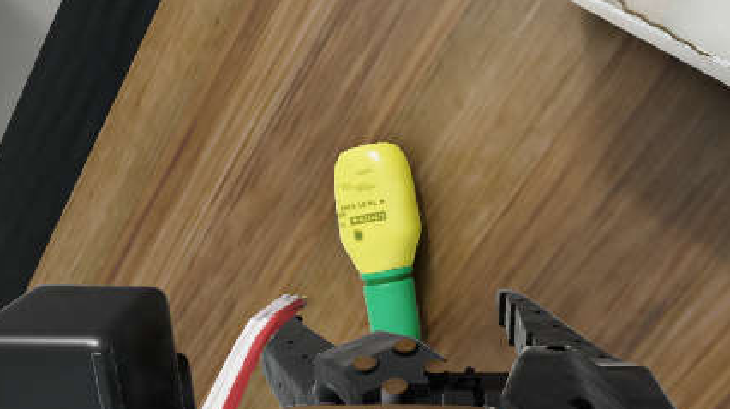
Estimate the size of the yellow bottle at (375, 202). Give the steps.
True span ≈ 6.1 cm
Endpoints: (366, 145), (389, 282)
Span in the image = √((389 - 366)² + (282 - 145)²) = 139 px
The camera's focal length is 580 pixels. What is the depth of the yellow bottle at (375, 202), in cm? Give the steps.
Depth = focal length × true span / span in the image = 580 × 6.1 / 139 = 25.5 cm
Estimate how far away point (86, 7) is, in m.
0.874
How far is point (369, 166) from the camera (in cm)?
25.5
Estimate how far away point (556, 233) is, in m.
0.243
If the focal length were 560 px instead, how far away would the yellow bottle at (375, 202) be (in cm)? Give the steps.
Depth = focal length × true span / span in the image = 560 × 6.1 / 139 = 24.6 cm
